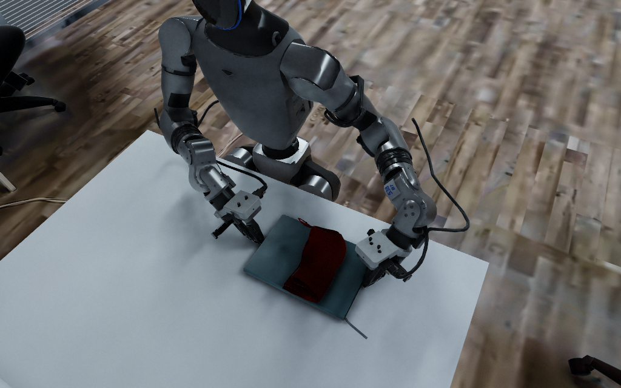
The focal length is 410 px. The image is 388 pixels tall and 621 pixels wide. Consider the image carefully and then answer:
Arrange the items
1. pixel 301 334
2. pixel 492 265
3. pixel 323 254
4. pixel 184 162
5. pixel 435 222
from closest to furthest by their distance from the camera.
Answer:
pixel 301 334 → pixel 323 254 → pixel 184 162 → pixel 492 265 → pixel 435 222

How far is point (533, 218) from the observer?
1.746 metres

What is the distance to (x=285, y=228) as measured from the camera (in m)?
0.859

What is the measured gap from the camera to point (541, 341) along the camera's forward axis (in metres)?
1.432

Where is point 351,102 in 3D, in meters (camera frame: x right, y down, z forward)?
(0.074, -0.165, 0.739)

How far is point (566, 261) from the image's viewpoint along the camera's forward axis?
1.615m

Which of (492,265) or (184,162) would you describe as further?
(492,265)

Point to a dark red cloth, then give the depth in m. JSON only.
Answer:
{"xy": [326, 254], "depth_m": 0.776}

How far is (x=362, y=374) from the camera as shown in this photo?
68.0cm

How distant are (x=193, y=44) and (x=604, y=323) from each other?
161.7 centimetres

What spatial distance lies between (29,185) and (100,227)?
145.3cm

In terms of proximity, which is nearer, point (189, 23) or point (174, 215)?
point (189, 23)

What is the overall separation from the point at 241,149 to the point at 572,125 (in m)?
1.808

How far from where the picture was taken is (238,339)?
0.730m

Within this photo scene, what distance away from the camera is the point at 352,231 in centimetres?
86.0

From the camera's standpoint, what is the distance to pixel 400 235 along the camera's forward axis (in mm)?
704

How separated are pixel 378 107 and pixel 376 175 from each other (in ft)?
1.627

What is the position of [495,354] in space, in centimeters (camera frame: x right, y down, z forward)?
(63.6, 55.3, 141.2)
